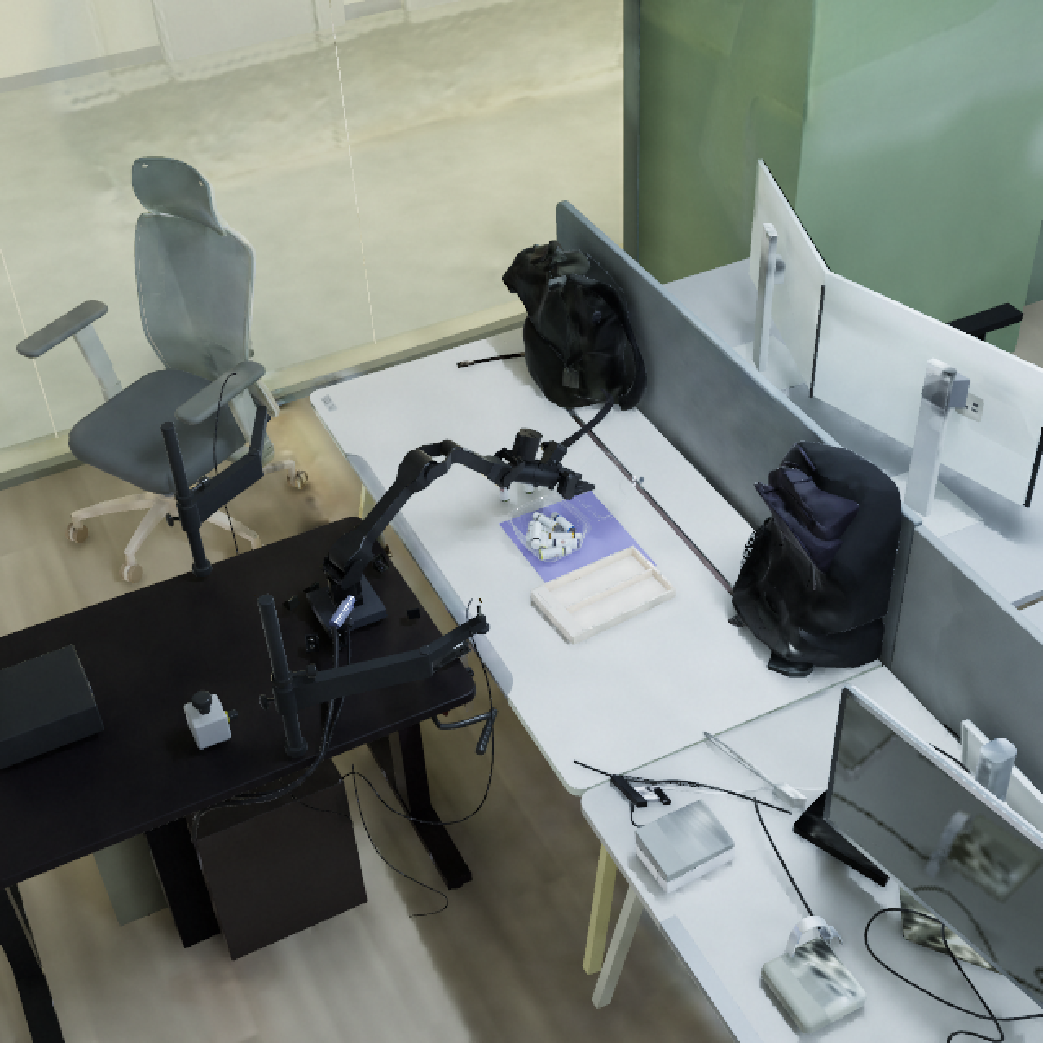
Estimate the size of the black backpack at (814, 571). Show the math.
Actual size ~ 51.5 cm
Endpoints: (798, 677), (835, 446)
Size in the image = sqrt((835 - 798)**2 + (677 - 446)**2) = 234 px
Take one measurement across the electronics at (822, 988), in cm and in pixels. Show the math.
Actual size ~ 15.6 cm
Endpoints: (788, 938), (841, 1016)
Size in the image = sqrt((841 - 788)**2 + (1016 - 938)**2) = 94 px
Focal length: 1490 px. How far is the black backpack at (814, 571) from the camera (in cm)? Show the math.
Distance = focal length * actual size / size in the image = 1490 * 51.5 / 234 = 327.9 cm
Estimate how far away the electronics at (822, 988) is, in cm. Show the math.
Distance = focal length * actual size / size in the image = 1490 * 15.6 / 94 = 247.3 cm
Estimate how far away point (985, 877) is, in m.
2.47
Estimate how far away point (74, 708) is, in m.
3.09
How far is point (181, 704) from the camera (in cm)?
321.7
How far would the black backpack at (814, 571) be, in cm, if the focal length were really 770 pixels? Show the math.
Distance = focal length * actual size / size in the image = 770 * 51.5 / 234 = 169.5 cm
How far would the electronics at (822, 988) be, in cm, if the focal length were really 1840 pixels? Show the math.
Distance = focal length * actual size / size in the image = 1840 * 15.6 / 94 = 305.4 cm
